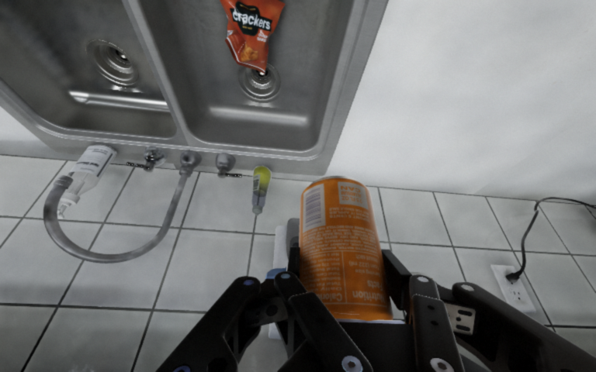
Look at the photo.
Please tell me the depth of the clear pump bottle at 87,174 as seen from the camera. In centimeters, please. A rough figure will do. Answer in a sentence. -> The scene depth at the clear pump bottle at 87,174 is 58 centimetres.
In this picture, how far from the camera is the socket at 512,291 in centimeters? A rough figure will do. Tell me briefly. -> The socket at 512,291 sits 63 centimetres from the camera.
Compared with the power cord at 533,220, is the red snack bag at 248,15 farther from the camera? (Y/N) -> N
